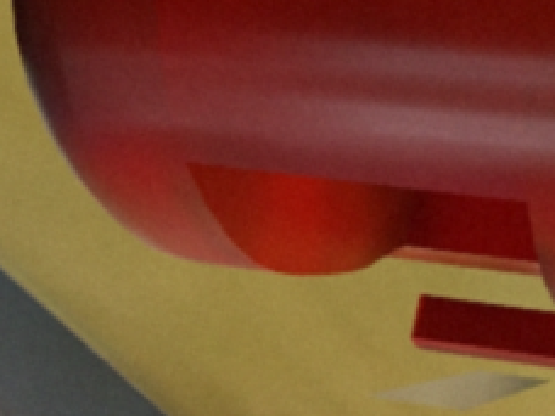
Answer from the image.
viewer distance to pixel x=195, y=86 (mm) ... 124
depth of pixel x=45, y=285 (mm) ... 426
pixel x=171, y=88 z distance from camera (mm) ... 125
range to pixel x=522, y=113 (mm) ... 115
direct distance pixel x=531, y=322–pixel x=300, y=15 (mm) ... 117
distance camera to pixel x=531, y=322 (mm) ... 225
depth order pixel x=300, y=15 vs pixel x=237, y=259 - farther ... pixel x=237, y=259
